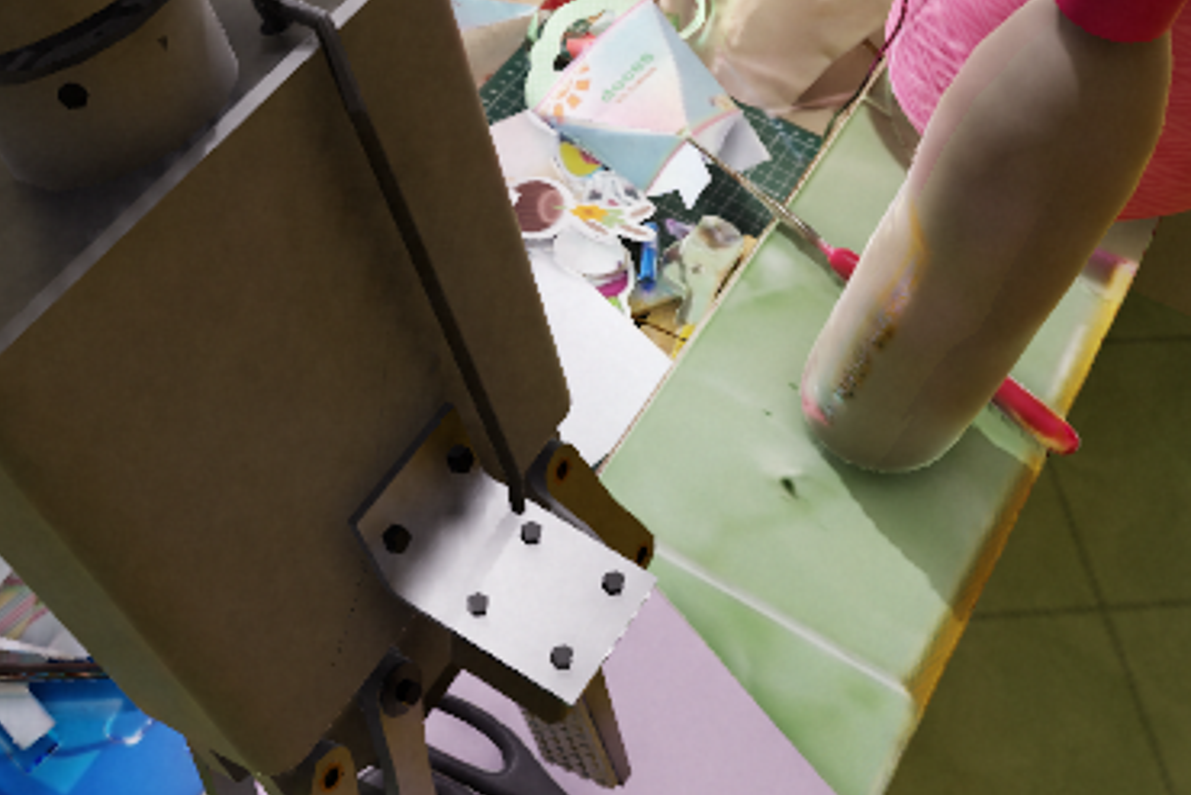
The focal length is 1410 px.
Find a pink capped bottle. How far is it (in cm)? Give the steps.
Location: (1050, 197)
Edge pixels: (898, 190), (1074, 281)
Size in pixels = √((1074 - 898)² + (281 - 190)²) = 198 px
True size ≈ 5.5 cm
Distance from the camera = focal length × true size / size in pixels = 1410 × 5.5 / 198 = 39.2 cm
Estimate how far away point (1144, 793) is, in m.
1.807
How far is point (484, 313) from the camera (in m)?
0.233
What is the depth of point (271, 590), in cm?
21.1
